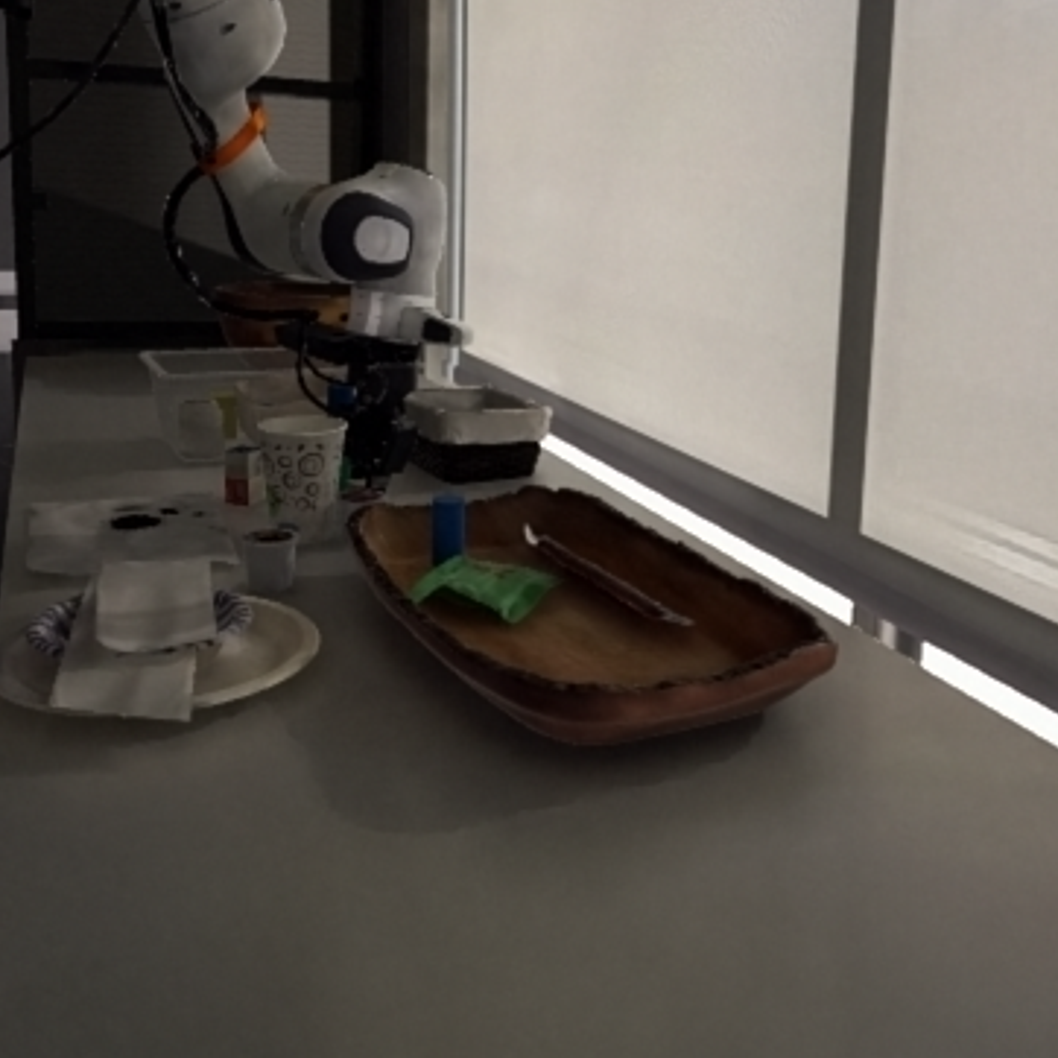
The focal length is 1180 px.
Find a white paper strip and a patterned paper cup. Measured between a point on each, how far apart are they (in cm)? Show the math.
White paper strip: pixel (124, 621), depth ≈ 82.5 cm
Patterned paper cup: pixel (308, 457), depth ≈ 113.5 cm
Gap across the image ≈ 10.4 cm
Depth gap = 113.5 − 82.5 = 31.0 cm
Straight-line distance = √(gap across the image² + depth gap²) = √(10.4² + 31.0²) = 32.7 cm
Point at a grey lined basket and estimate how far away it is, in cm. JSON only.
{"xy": [507, 431], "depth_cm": 141.4}
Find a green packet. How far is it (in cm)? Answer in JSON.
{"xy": [501, 591], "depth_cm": 94.7}
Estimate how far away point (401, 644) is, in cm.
92.4
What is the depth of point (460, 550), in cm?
105.5
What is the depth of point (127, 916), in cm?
57.6
